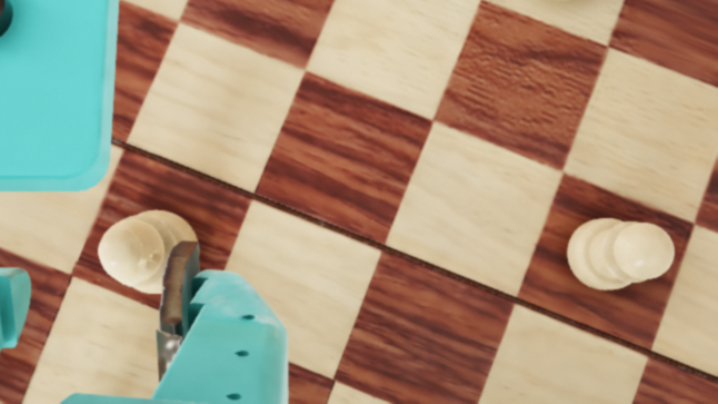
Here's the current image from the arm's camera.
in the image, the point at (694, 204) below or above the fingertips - above
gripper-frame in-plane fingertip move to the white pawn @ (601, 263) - 8.5 cm right / 1.7 cm down
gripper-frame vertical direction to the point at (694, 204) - down
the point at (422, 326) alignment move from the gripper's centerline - 5.0 cm right / 3.4 cm down
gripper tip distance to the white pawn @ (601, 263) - 9.6 cm
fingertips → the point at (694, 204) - 12.4 cm
